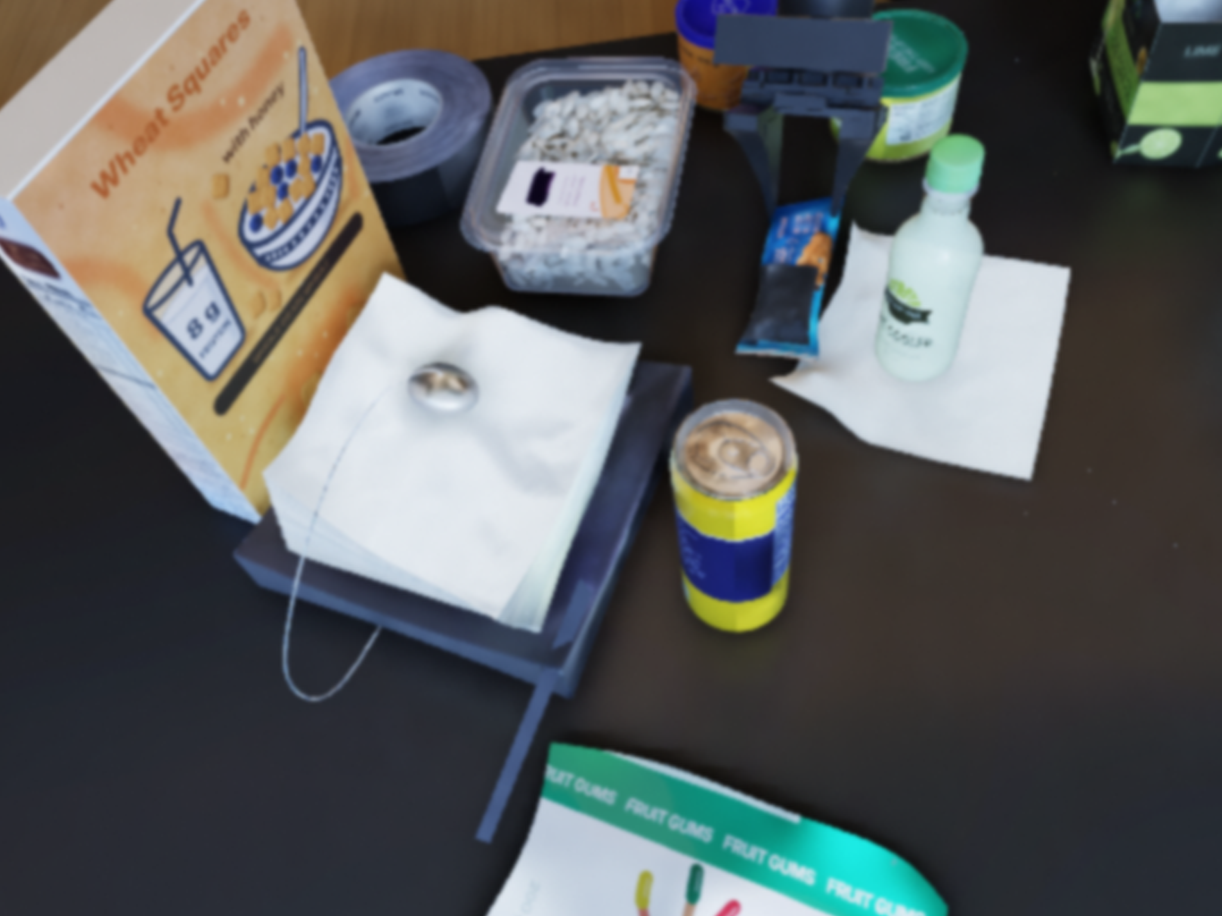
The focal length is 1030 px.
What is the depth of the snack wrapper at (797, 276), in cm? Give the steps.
Real size ≈ 4.3 cm
Edges: (759, 271), (825, 281)
Size in the image = √((825 - 759)² + (281 - 271)²) = 67 px
Depth = focal length × real size / size in the image = 1030 × 4.3 / 67 = 66.1 cm
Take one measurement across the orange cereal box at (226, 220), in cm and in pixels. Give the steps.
Real size ≈ 19.9 cm
Edges: (77, 348), (342, 122)
Size in the image = √((342 - 77)² + (348 - 122)²) = 348 px
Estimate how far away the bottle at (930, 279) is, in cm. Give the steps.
Real size ≈ 4.5 cm
Edges: (886, 272), (972, 286)
Size in the image = √((972 - 886)² + (286 - 272)²) = 87 px
Depth = focal length × real size / size in the image = 1030 × 4.5 / 87 = 53.3 cm
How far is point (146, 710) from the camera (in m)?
0.602
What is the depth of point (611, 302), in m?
0.712
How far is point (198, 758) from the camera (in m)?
0.580
